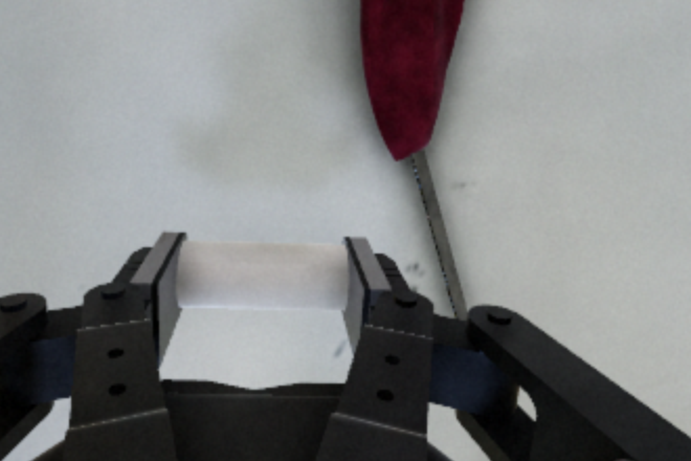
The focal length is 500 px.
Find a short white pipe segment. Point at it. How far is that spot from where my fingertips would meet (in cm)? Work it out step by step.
Where the fingertips would meet: at (263, 272), depth ≈ 15.0 cm
Short white pipe segment: at (319, 288), depth ≈ 13.8 cm
Ahead = object depth − fingertip depth = 13.8 − 15.0 = -1.2 cm
Right of the fingertips ≈ 1.6 cm
Down from the fingertips ≈ 0.2 cm
Straight-line distance = √(ahead² + right² + down²) = √((-1.2)² + 1.6² + 0.2²) = 2.0 cm
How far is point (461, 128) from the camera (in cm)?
21.0
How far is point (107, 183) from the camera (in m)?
0.210
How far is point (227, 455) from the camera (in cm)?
6.8
